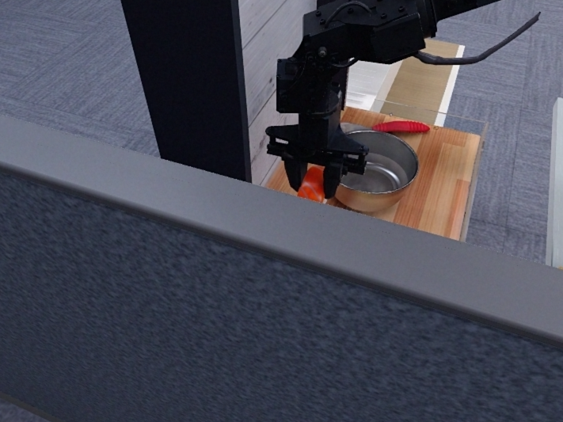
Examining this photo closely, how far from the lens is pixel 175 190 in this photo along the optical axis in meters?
0.299

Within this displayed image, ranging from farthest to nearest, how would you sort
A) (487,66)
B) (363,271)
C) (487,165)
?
(487,66)
(487,165)
(363,271)

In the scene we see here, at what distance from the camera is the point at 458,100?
5.837 feet

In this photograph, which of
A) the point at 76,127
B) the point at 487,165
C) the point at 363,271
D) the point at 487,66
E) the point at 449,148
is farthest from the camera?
the point at 487,66

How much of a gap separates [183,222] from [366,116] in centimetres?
50.7

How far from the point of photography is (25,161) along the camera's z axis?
1.050ft

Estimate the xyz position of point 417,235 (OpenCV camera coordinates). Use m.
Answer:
(0.075, 0.013, 0.272)

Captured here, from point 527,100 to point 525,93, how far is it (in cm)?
4.5

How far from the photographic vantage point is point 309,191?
49.7cm

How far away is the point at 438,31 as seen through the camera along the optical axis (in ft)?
6.986

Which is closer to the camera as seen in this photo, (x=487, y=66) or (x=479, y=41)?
(x=487, y=66)

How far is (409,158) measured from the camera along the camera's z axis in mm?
616

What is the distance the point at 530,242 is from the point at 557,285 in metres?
1.208

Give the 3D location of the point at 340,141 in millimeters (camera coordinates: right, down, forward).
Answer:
(54, -65, 460)

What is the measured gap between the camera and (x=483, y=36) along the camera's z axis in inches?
82.51

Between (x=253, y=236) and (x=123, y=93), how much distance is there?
172.8 centimetres

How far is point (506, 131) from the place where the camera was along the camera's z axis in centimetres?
165.8

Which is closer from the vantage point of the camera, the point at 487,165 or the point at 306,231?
the point at 306,231

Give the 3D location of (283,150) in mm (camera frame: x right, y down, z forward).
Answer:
(2, -59, 483)

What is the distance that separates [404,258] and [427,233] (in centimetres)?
2.3

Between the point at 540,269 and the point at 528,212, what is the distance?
50.55 inches

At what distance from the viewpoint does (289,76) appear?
1.302 feet

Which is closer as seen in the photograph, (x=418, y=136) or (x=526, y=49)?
(x=418, y=136)
